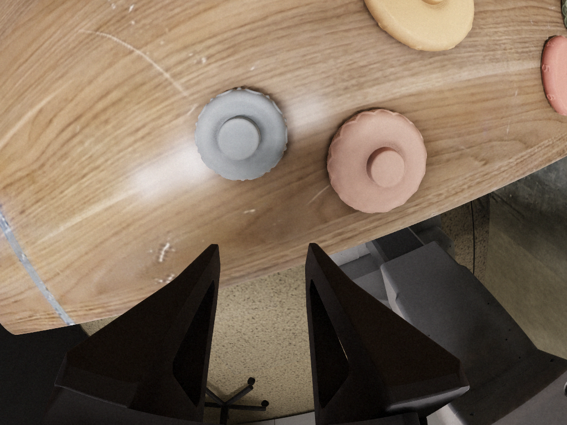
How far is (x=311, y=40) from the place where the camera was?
6.29 inches

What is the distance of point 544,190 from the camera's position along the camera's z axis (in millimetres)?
772

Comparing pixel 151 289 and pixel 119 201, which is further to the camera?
pixel 151 289

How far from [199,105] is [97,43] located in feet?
0.328

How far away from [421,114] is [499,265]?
1.587 meters

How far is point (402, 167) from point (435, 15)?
11.4 centimetres

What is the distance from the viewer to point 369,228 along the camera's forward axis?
219 millimetres

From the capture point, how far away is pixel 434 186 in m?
0.207

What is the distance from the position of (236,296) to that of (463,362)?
1137mm

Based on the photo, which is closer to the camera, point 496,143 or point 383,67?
point 383,67

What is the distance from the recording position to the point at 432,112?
7.17 inches

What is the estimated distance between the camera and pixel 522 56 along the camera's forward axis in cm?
15.8

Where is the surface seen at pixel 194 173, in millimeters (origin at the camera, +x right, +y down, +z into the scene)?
(-64, -28, 193)

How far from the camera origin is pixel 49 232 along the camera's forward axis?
20.5 cm

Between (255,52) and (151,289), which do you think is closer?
(255,52)

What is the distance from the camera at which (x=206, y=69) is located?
0.164m

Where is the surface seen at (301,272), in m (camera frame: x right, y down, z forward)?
(0.085, 0.284, 1.291)
